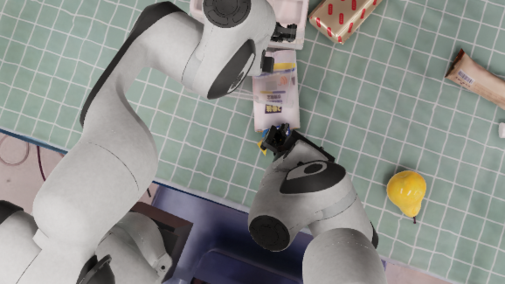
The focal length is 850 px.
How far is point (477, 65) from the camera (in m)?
1.73
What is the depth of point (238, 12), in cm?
120.2
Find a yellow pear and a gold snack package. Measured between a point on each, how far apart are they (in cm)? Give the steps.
Yellow pear: at (400, 191), depth ≈ 167.6 cm
Gold snack package: at (342, 18), depth ≈ 175.3 cm
Difference across the image ≈ 36.0 cm
Depth difference = 175.3 − 167.6 = 7.7 cm
Distance = √(difference across the image² + depth difference²) = √(36.0² + 7.7²) = 36.8 cm
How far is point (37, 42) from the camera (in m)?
1.85
